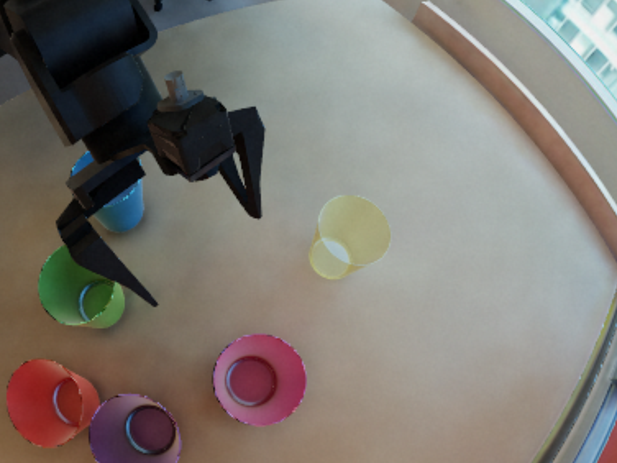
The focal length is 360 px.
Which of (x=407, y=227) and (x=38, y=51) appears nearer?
(x=38, y=51)

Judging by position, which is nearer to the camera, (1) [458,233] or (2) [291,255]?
(2) [291,255]

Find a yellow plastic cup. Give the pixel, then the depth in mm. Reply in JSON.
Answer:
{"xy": [337, 250], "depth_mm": 436}

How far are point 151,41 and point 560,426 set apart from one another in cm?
69.3

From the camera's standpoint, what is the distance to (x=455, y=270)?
1.547ft

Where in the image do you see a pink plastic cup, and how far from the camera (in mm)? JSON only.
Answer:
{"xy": [245, 385], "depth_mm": 344}

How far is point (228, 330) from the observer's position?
0.366 metres

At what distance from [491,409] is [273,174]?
430mm

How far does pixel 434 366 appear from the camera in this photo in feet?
1.328

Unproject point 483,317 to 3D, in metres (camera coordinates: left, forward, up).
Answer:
(-0.245, 0.452, -0.117)

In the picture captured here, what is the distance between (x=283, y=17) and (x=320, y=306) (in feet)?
1.849

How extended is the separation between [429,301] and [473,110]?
42.8cm

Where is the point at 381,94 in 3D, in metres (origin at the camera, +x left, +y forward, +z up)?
(-0.129, 0.588, 0.238)

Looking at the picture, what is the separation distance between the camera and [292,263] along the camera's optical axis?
0.417m

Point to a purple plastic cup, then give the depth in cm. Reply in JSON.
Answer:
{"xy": [128, 440], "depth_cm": 28.5}

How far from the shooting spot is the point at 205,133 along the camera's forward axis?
5.10 inches

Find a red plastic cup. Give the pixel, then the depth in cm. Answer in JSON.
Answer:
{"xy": [56, 396], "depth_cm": 28.3}

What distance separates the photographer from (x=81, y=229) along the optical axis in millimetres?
180

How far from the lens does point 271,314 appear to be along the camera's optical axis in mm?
386

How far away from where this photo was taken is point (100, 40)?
0.155 metres

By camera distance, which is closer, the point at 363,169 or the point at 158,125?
the point at 158,125
